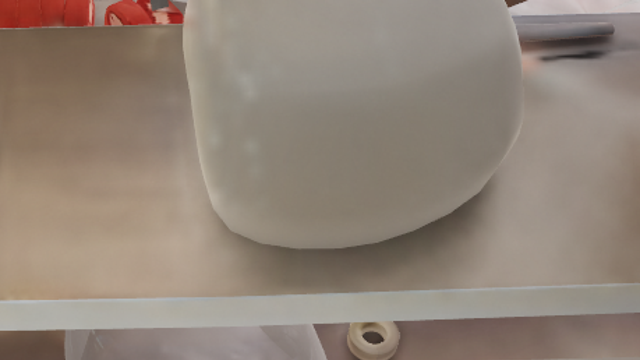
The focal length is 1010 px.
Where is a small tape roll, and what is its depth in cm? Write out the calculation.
Pixel: (389, 332)
Endpoints: (347, 341), (398, 341)
Size in the image = 398 - 347 = 51 px
Real size: about 5.3 cm
Distance = focal length * real size / size in the image = 1010 * 5.3 / 51 = 105.0 cm
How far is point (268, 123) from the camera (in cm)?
67.7
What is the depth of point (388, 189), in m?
0.704
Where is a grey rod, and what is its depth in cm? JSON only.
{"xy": [551, 32], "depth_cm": 89.3}
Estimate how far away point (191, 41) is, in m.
0.769
